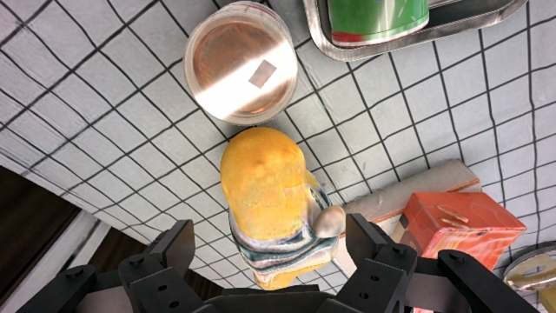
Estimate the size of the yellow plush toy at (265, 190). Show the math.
Actual size: about 15.0 cm
Endpoints: (233, 138), (313, 269)
Apparent size = sqrt((313 - 233)^2 + (269 - 138)^2) = 153 px
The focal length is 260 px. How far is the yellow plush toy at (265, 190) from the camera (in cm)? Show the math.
Depth = focal length * actual size / apparent size = 260 * 15.0 / 153 = 25.5 cm
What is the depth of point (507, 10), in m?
0.207
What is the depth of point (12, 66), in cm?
24.1
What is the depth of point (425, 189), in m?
0.308
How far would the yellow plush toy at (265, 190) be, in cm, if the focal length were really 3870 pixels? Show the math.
Depth = focal length * actual size / apparent size = 3870 * 15.0 / 153 = 379.4 cm
